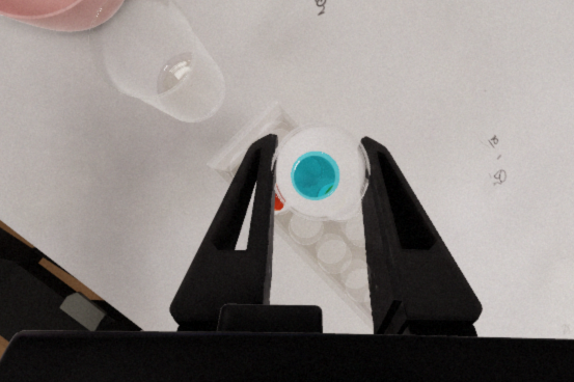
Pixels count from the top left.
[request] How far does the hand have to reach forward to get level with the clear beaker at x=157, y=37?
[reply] 0.218 metres.
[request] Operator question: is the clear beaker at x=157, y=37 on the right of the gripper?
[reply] No.
